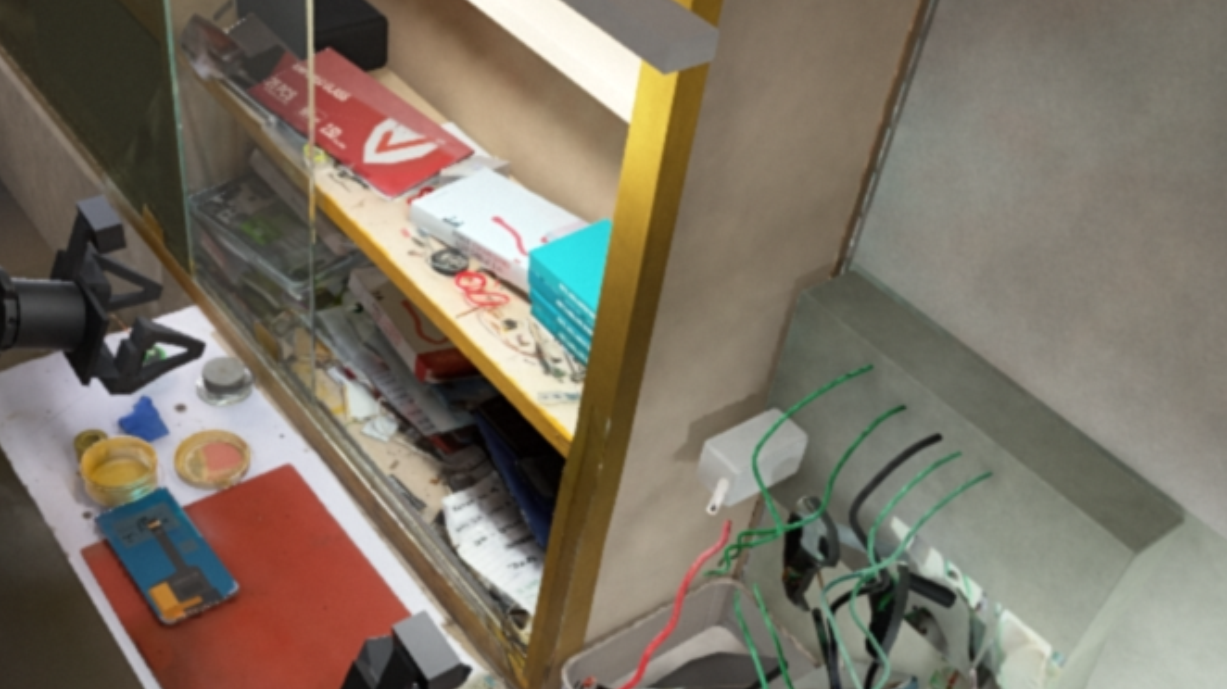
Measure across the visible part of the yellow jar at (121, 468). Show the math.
Actual size ≈ 6.6 cm
Edge pixels: (83, 481), (157, 456)
Size in pixels = √((157 − 83)² + (481 − 456)²) = 78 px
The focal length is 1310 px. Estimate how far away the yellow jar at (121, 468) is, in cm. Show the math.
Distance = focal length × actual size ÷ size in pixels = 1310 × 6.6 ÷ 78 = 110.8 cm
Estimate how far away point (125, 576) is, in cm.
107.2
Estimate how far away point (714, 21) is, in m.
0.616
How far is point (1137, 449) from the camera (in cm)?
71.5
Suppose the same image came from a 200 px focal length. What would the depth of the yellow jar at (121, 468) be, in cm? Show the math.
Distance = focal length × actual size ÷ size in pixels = 200 × 6.6 ÷ 78 = 16.9 cm
